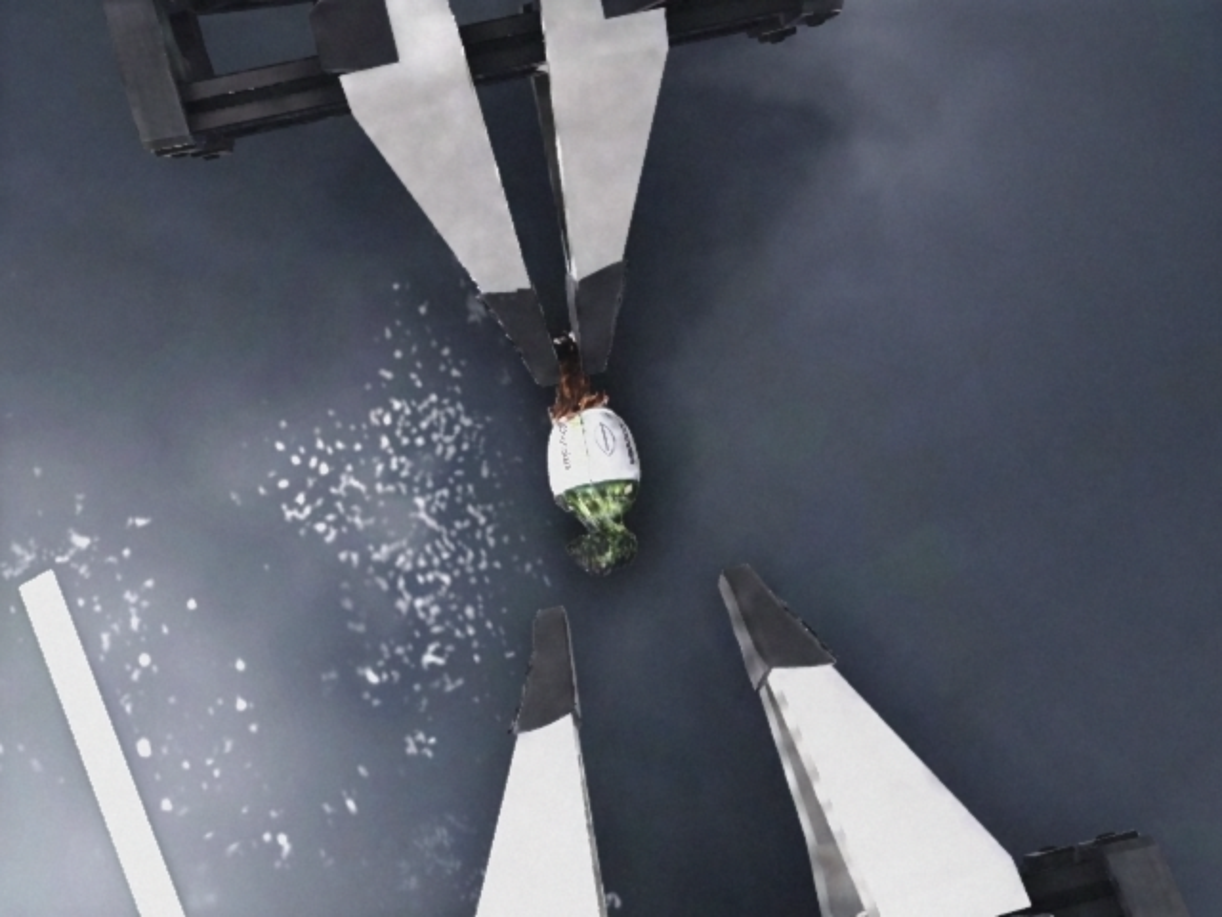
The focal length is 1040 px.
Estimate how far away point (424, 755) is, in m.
0.254
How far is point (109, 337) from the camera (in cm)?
28.0
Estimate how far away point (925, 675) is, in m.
0.261
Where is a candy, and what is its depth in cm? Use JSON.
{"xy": [602, 537], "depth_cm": 24.3}
